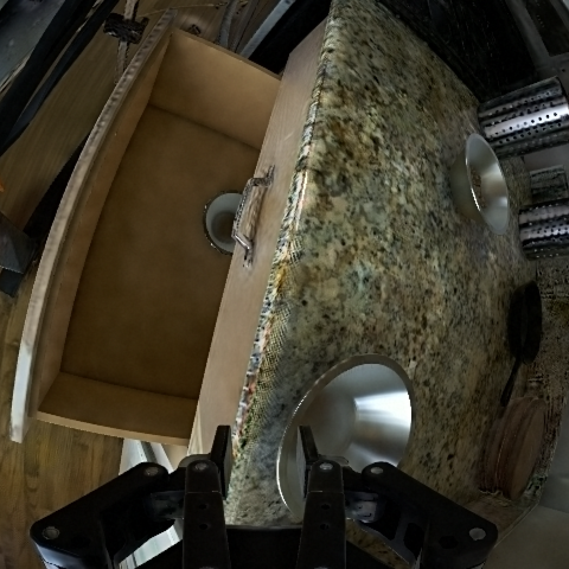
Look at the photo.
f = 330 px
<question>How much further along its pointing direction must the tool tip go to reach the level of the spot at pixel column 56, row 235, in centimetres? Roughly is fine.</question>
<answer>18</answer>
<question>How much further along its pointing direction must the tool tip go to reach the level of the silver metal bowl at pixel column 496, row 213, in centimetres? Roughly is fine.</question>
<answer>24</answer>
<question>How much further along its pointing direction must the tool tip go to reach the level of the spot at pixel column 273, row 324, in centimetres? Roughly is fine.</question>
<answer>10</answer>
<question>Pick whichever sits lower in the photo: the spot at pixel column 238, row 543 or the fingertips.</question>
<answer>the spot at pixel column 238, row 543</answer>
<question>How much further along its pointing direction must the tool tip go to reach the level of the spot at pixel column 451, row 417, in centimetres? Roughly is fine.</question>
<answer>20</answer>
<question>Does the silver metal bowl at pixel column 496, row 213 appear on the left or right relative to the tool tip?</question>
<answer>right</answer>
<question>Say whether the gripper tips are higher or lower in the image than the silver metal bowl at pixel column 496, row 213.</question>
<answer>lower</answer>
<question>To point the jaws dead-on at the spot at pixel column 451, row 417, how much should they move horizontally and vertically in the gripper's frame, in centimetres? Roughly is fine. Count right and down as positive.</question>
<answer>25, 10</answer>
